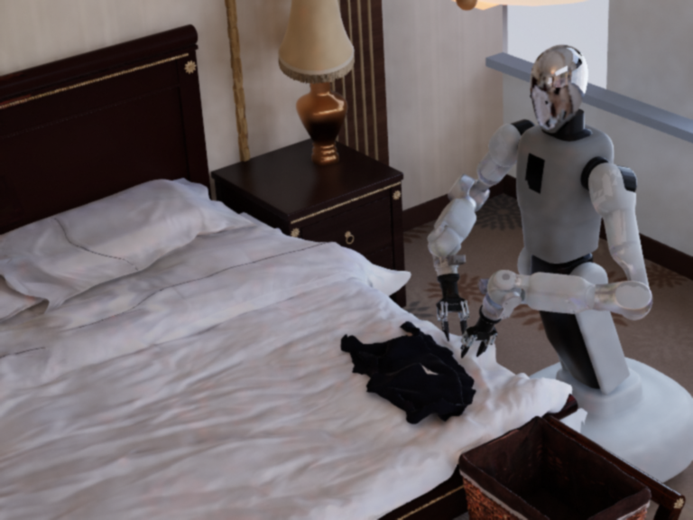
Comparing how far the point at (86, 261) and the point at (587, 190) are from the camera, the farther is the point at (86, 261).
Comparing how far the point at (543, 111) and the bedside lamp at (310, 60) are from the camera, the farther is the bedside lamp at (310, 60).
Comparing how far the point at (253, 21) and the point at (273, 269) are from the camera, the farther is the point at (253, 21).
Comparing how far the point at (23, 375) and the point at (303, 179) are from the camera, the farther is the point at (303, 179).
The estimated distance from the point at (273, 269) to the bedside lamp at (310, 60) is 0.99 m.
